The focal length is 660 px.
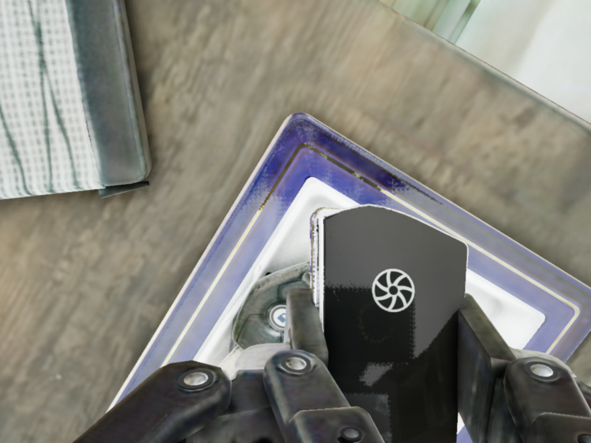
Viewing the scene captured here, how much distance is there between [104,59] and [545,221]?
183 mm

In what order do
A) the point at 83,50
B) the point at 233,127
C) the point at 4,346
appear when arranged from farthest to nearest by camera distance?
the point at 4,346
the point at 233,127
the point at 83,50

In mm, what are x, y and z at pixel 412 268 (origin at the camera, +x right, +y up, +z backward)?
(28, -11, -159)

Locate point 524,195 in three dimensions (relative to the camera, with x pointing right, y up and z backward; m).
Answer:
(0.093, 0.011, -0.267)

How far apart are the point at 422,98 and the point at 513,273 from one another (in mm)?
75

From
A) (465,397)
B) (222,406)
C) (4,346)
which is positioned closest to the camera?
(222,406)

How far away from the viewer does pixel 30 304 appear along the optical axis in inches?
10.87

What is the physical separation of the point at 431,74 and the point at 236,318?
122mm

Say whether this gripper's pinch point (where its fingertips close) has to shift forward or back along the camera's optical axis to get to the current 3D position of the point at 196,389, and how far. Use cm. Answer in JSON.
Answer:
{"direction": "back", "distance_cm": 5.8}

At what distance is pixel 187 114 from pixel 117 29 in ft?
0.135

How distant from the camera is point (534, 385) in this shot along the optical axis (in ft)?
0.395

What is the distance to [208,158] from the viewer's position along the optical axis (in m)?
0.260

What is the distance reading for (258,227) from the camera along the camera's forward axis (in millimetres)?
242

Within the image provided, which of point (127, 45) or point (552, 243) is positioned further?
point (552, 243)

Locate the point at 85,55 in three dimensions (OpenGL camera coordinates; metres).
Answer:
(-0.073, 0.058, -0.228)

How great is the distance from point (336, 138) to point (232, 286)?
0.068 metres

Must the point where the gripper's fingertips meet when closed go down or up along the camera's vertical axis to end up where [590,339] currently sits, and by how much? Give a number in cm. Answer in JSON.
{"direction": "down", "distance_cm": 2.5}

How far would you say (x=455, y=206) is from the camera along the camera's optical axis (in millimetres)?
241

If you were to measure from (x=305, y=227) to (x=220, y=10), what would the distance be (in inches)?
3.50

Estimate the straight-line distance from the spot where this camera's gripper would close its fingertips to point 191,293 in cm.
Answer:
9.7

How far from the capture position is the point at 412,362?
15.5 centimetres

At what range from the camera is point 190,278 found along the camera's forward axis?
247 mm

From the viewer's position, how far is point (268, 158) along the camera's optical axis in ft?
0.769

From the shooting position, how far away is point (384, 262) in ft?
0.519

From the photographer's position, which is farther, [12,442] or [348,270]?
[12,442]

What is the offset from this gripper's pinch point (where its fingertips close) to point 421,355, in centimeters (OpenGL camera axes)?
(0.8, -0.5, 1.6)

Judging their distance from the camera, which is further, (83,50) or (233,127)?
(233,127)
